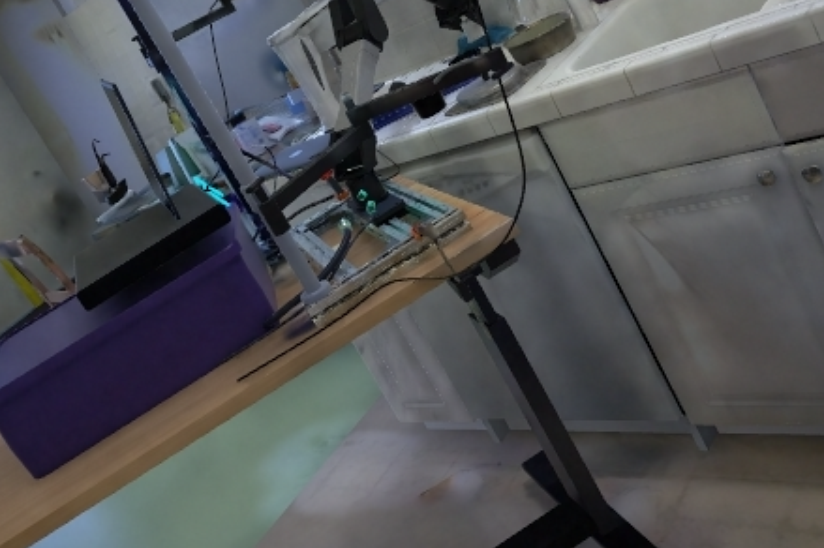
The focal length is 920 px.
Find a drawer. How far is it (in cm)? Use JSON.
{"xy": [674, 130], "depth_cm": 166.4}
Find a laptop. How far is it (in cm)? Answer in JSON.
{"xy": [96, 274], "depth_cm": 156.9}
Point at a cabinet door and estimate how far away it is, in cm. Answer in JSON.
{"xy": [723, 243], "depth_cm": 172.2}
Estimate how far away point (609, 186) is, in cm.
181.4
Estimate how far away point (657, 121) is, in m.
1.675
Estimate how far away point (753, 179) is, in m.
1.619
